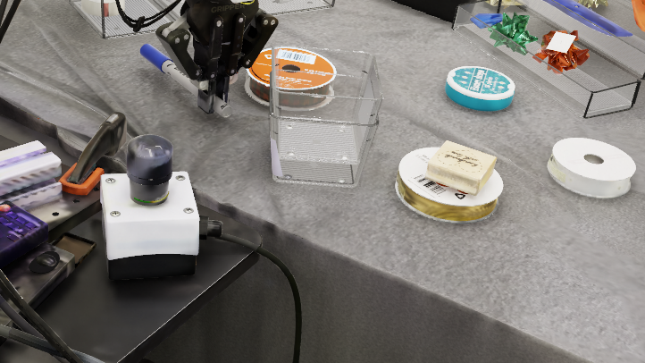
Could you estimate how far pixel (450, 101) is from the camera in mm? Return JSON.
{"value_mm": 1131}

Pixel (131, 293) is how far from the camera in mm? Return JSON.
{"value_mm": 779}

What is the distance between the camera and the orange-red gift bow at (560, 58) in mm? Return JSON.
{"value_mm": 1189}

